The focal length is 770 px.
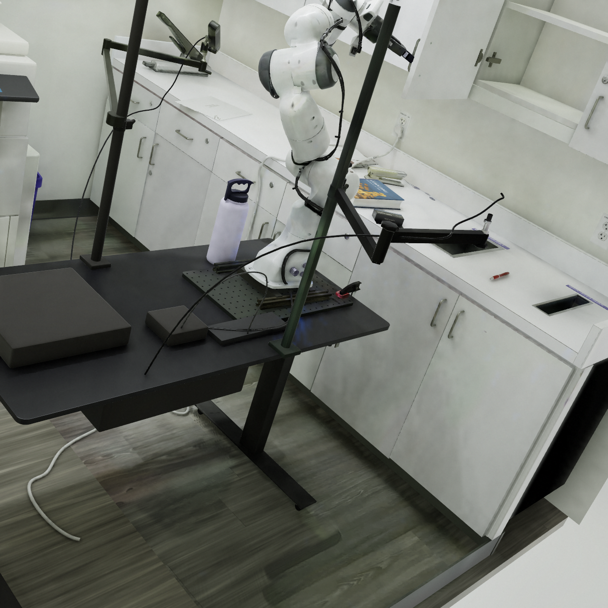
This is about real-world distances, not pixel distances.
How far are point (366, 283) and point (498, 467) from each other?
0.796m

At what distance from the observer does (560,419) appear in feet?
7.948

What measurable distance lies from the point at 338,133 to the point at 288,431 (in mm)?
1398

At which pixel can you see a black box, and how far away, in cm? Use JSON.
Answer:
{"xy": [42, 333], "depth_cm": 173.1}

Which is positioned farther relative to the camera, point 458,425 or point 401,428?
point 401,428

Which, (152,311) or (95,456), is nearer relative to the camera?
(152,311)

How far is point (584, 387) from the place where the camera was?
252.6cm

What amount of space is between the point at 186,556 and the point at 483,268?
4.500ft

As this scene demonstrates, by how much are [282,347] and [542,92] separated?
155.0 cm

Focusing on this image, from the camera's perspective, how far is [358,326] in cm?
231.4

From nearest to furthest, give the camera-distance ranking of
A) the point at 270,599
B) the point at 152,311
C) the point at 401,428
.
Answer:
the point at 152,311 → the point at 270,599 → the point at 401,428

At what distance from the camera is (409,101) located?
10.914 ft

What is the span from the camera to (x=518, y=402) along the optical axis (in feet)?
8.081

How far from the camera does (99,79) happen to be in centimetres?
381.9

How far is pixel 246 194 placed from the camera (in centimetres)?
233.3

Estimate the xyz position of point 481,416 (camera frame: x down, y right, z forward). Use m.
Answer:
(0.373, 0.591, 2.568)

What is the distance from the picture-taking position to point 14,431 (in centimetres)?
259.6

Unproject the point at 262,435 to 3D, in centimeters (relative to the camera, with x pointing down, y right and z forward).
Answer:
(46.4, -14.6, 272.3)
